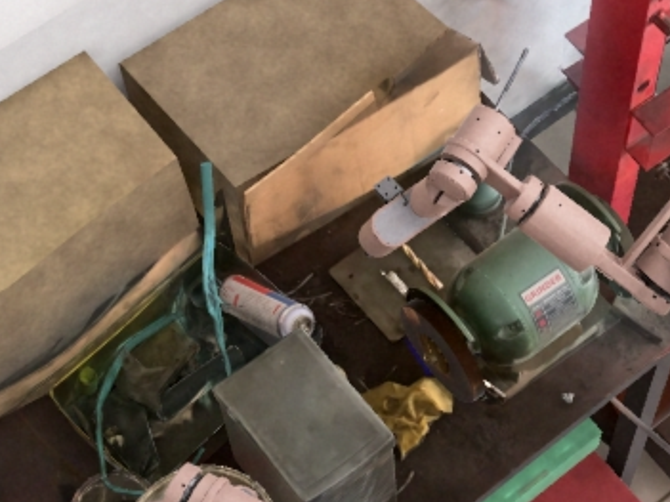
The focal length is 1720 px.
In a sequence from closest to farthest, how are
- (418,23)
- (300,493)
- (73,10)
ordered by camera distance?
(300,493) → (73,10) → (418,23)

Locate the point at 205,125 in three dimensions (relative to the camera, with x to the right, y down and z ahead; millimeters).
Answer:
(-174, -169, 2329)

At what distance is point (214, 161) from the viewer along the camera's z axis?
230.3cm

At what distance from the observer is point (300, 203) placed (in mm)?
2360

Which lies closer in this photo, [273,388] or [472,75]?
[273,388]

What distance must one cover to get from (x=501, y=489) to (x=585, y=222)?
0.548 m

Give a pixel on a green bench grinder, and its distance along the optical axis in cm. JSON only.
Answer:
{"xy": [512, 304], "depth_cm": 223.6}

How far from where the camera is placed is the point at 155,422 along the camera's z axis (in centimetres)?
238.9

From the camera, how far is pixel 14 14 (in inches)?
85.40

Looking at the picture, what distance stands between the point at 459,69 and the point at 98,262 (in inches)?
22.06

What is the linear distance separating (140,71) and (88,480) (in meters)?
0.558

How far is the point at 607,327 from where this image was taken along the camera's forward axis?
7.944ft

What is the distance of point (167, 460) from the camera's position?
236.3 cm

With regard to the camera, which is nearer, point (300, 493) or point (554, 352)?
point (300, 493)

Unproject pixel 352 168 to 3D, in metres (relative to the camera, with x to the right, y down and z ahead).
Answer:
(0.024, -0.113, 2.372)

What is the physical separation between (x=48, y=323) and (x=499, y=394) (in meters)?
0.595

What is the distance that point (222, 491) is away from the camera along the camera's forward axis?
72.93 inches

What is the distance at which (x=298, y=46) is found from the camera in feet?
7.813

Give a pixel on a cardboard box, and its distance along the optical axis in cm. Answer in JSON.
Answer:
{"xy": [79, 222], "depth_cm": 219.5}
